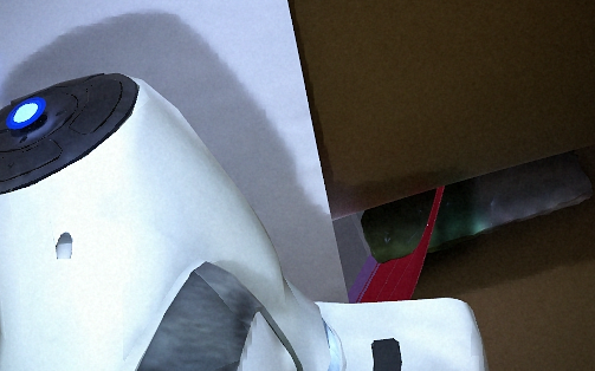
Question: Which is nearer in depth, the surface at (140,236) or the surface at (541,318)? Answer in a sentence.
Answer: In this photo, of the surface at (140,236) and the surface at (541,318), the one closer to the camera is the surface at (140,236).

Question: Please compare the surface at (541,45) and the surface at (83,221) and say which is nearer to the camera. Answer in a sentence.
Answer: Of the surface at (83,221) and the surface at (541,45), the one nearer the lens is the surface at (83,221).

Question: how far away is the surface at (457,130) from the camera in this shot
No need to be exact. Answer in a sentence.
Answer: The surface at (457,130) has a depth from the camera of 102 centimeters.

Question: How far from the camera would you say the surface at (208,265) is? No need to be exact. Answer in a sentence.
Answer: Measured from the camera, the surface at (208,265) is 71 centimeters away.

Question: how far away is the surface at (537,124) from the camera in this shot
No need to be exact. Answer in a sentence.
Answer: The photo places the surface at (537,124) at a depth of 104 centimeters.

